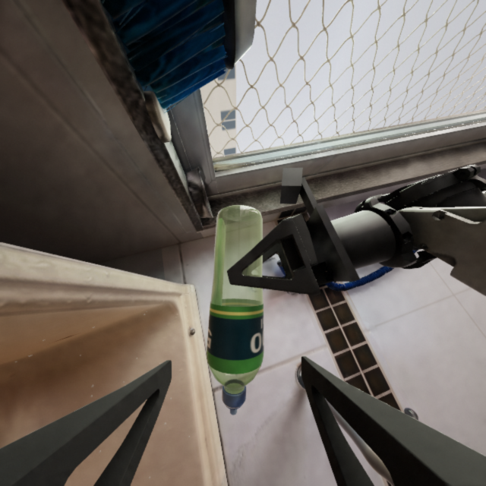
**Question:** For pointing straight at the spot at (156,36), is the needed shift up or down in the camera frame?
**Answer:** up

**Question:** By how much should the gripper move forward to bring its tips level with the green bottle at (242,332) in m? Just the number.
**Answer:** 0.035

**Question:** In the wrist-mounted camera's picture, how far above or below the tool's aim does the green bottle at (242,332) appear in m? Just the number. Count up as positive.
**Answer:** +0.002

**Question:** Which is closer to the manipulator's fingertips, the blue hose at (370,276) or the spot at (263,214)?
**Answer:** spot at (263,214)

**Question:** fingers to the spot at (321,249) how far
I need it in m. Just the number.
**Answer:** 0.122

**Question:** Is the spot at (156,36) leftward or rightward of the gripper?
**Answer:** left

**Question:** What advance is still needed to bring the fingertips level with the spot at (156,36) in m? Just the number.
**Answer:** 0.007

